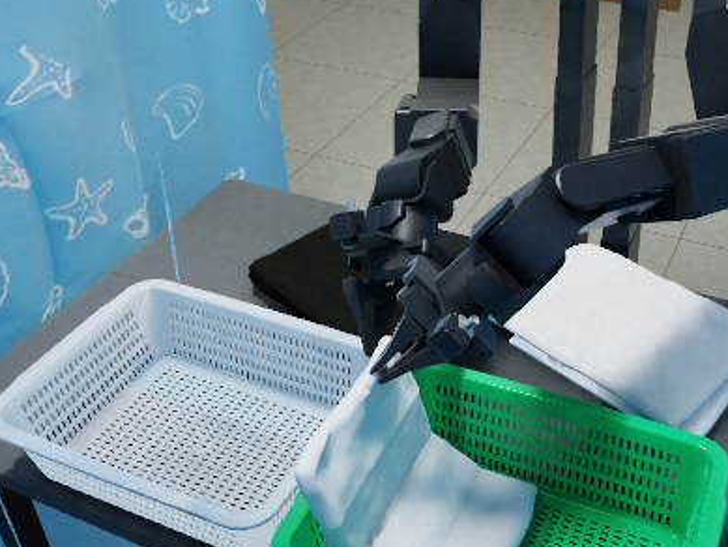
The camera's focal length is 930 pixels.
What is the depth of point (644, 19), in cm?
135.1
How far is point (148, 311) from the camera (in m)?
1.10
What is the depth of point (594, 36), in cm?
145.7
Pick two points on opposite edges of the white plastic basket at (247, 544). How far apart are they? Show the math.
Actual size ≈ 25.1 cm
Edges: (126, 509), (214, 294)
Size in pixels = √((214 - 126)² + (509 - 294)²) = 232 px
